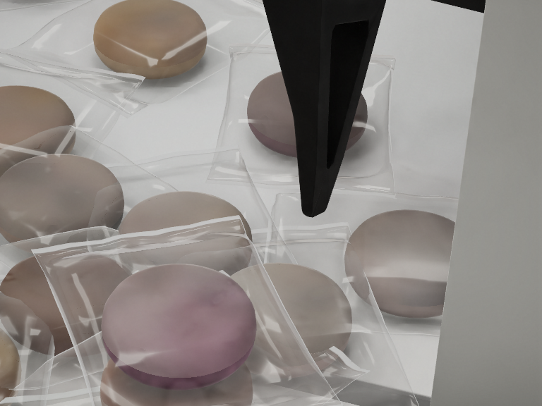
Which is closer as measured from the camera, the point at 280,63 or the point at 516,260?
the point at 516,260

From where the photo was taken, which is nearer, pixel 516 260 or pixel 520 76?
pixel 520 76

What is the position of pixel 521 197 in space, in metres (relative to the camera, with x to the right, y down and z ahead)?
(0.062, -0.001, 0.407)

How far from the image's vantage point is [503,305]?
0.428 m

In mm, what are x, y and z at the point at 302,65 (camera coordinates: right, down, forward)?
(9, -39, 470)

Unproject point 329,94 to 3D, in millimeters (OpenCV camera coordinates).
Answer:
(18, -33, 505)

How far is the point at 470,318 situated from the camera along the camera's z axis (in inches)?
17.07

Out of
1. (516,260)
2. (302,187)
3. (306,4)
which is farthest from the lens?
(302,187)

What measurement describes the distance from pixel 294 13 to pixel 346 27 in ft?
0.161

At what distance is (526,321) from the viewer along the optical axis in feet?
1.406

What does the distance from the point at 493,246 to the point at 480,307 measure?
0.068ft

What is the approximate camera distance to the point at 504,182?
405 millimetres

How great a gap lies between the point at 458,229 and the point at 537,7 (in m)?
0.068

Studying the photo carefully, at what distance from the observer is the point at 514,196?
0.407m

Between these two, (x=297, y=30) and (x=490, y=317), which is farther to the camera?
(x=297, y=30)

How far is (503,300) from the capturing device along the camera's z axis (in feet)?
1.401

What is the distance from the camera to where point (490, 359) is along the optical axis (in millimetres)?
440

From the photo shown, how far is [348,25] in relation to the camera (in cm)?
50.8

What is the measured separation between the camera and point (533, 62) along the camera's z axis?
384 mm

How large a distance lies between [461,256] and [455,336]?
0.089 ft

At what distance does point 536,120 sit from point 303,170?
0.359 feet

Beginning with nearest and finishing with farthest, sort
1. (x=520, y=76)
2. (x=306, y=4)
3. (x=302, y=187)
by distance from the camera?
(x=520, y=76)
(x=306, y=4)
(x=302, y=187)

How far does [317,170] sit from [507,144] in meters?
0.098
